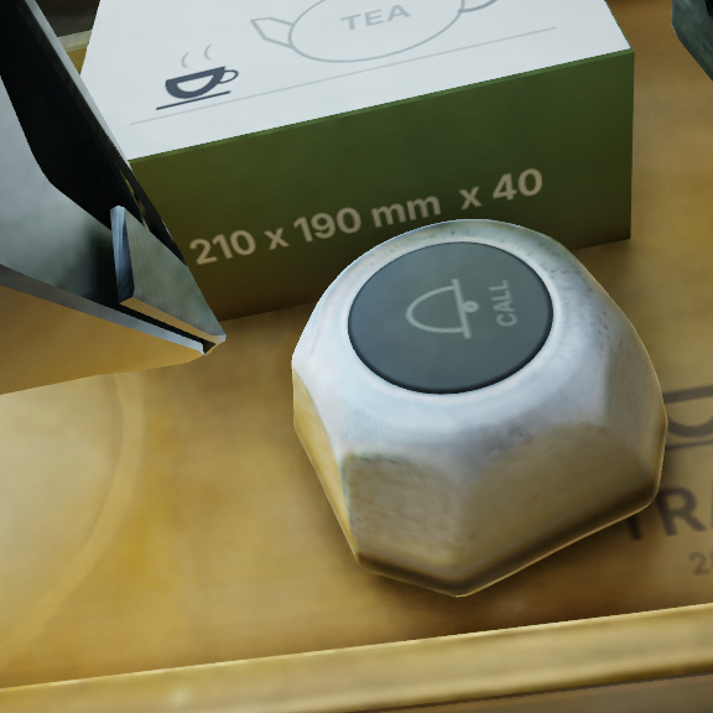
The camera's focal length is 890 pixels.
How far does the camera sit from the spot at pixel <151, 492>?
About 17.7 cm from the camera.
Let me know whether the spot at pixel <108, 269> is farther from the camera than 10 cm.
no
Out of the spot at pixel <520, 323> and the spot at pixel <254, 477>, which one is the farther away?
The spot at pixel <254, 477>.
what is distance of the spot at pixel <162, 492> to the camera
Estimated at 17.6 cm.
Checking: how far is the spot at pixel <478, 95> from my camera right now?
16.3 cm, roughly.
